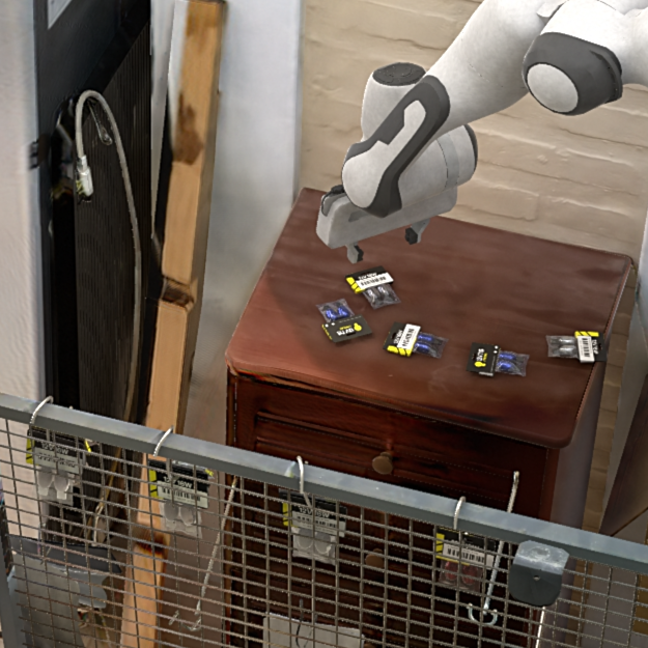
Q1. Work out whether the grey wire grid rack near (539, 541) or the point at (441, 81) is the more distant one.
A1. point at (441, 81)

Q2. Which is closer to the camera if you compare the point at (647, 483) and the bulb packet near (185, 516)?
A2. bulb packet near (185, 516)

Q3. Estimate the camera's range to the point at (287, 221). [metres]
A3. 3.73

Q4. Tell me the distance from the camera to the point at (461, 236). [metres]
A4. 3.72

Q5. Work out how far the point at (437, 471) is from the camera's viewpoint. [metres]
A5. 3.53

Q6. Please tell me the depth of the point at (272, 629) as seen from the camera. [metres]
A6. 2.68

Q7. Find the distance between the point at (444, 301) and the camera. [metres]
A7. 3.61

